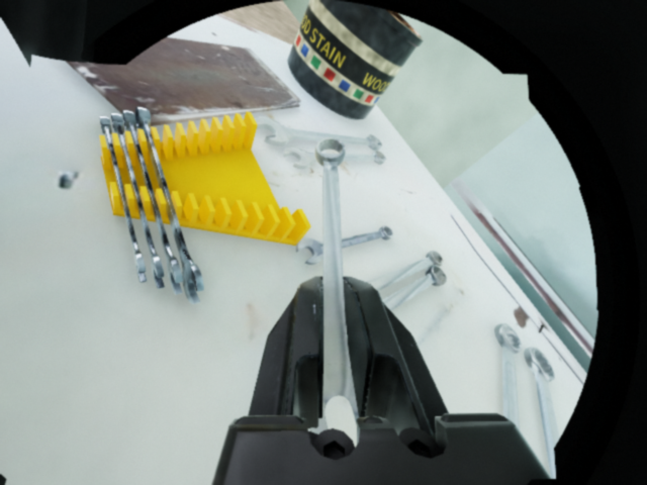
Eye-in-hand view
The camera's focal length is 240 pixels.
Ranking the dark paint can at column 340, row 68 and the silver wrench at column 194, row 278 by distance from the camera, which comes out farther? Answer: The dark paint can
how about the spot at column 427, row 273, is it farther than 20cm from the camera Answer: Yes
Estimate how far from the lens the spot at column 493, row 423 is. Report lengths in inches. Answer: About 1.1in
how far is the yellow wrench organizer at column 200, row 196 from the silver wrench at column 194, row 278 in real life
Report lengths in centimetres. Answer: About 6.8cm
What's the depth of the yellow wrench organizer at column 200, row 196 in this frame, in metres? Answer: About 0.158m
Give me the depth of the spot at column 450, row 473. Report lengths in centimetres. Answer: About 2.4cm
